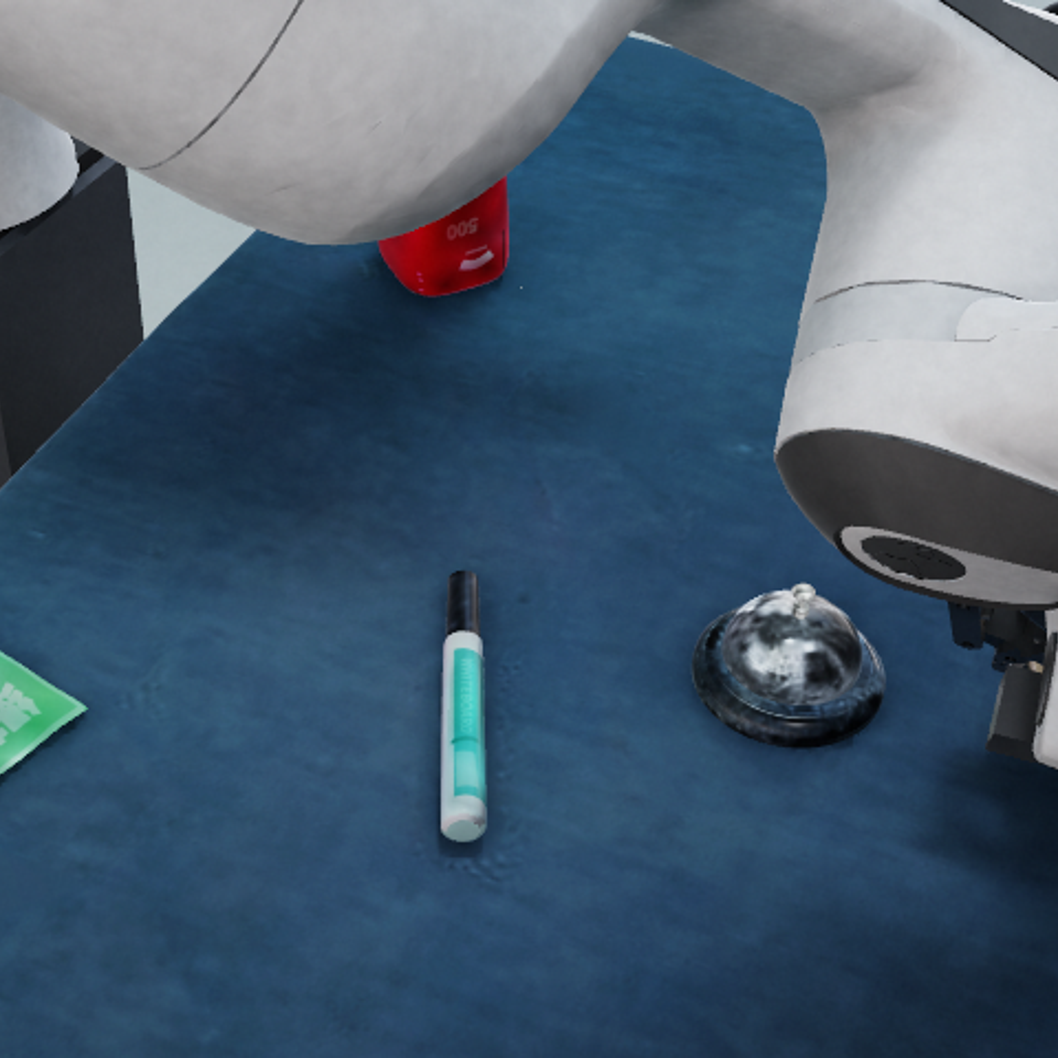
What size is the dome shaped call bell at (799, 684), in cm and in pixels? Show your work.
Physical size ≈ 8.1 cm
Edges: (727, 612), (850, 736)
Apparent size = √((850 - 727)² + (736 - 612)²) = 175 px
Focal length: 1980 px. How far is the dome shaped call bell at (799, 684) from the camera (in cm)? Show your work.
Depth = focal length × physical size / apparent size = 1980 × 8.1 / 175 = 91.6 cm
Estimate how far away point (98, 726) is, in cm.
82.8
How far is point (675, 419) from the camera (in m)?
1.001
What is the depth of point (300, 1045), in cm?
71.9
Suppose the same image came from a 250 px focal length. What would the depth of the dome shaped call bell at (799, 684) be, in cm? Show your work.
Depth = focal length × physical size / apparent size = 250 × 8.1 / 175 = 11.6 cm
